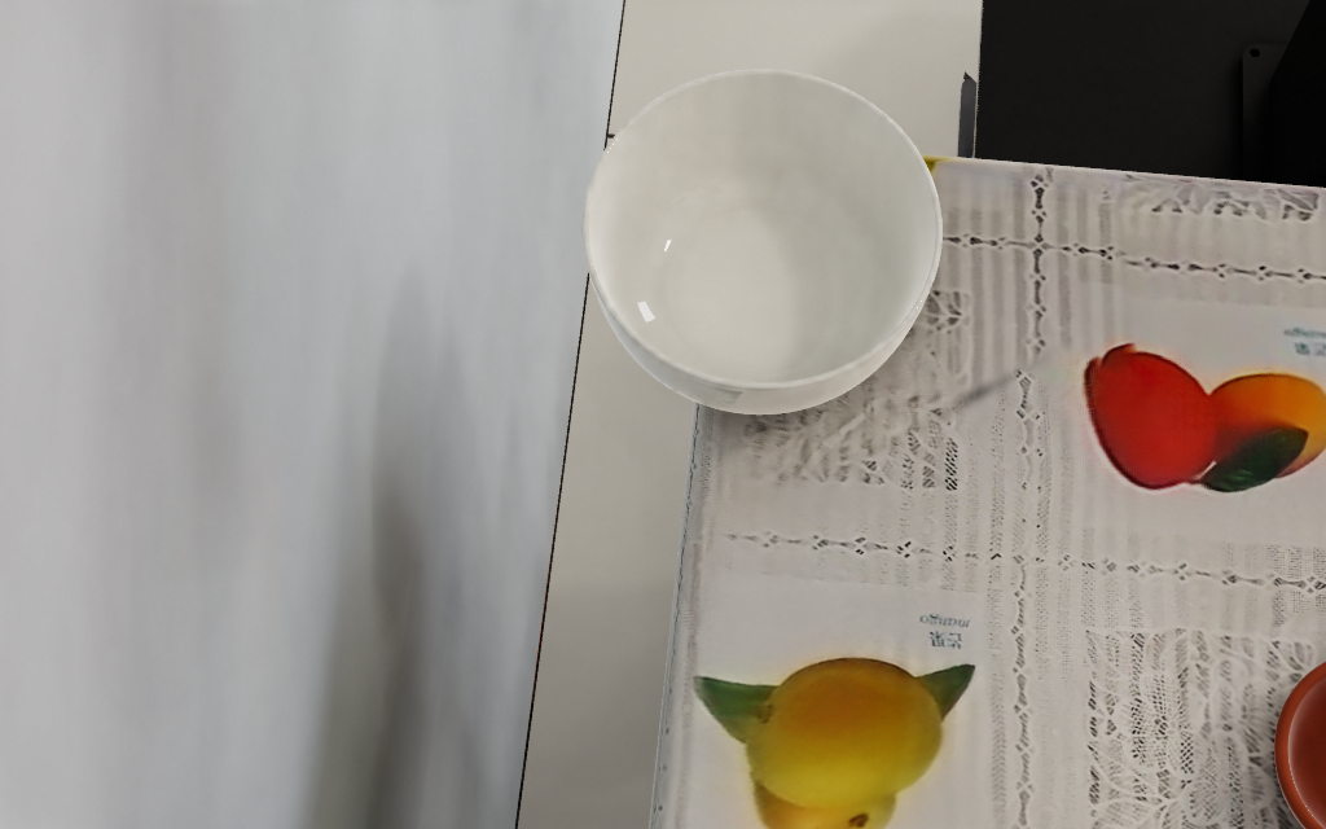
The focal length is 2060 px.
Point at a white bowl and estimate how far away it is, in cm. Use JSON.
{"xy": [733, 268], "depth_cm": 77.5}
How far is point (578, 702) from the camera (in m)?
1.478
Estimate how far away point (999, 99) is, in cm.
136.9
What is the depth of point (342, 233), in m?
0.710
